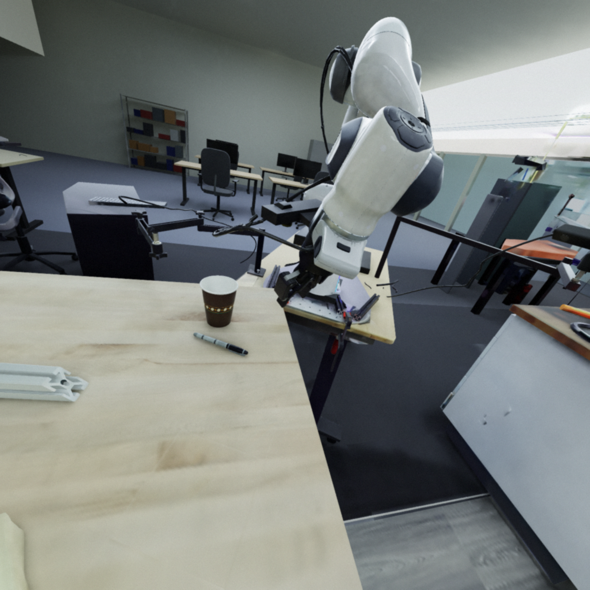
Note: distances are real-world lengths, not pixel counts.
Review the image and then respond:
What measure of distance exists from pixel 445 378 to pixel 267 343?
6.222ft

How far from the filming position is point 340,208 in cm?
32.8

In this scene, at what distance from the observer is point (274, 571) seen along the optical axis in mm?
276

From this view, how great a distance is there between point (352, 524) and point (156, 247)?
1299 mm

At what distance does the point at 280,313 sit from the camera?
71.5cm

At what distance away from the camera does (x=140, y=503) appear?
0.304 m

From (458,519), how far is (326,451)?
2.097ft

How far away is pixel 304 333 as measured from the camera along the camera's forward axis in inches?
82.18

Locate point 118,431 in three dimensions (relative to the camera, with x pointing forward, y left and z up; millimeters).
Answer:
(369, 265, -204)

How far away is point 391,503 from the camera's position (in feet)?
3.684

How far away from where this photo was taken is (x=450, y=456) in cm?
137.5

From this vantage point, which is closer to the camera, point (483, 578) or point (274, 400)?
point (274, 400)

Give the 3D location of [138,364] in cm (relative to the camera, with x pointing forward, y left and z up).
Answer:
(47.7, 30.4, -13.4)

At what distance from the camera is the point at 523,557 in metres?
1.041

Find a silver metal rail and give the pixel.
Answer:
(42, 380)

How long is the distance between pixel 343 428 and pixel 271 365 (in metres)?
1.101

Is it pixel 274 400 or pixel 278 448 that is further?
pixel 274 400

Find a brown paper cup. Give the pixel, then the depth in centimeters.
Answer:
[214,294], 55.2 centimeters
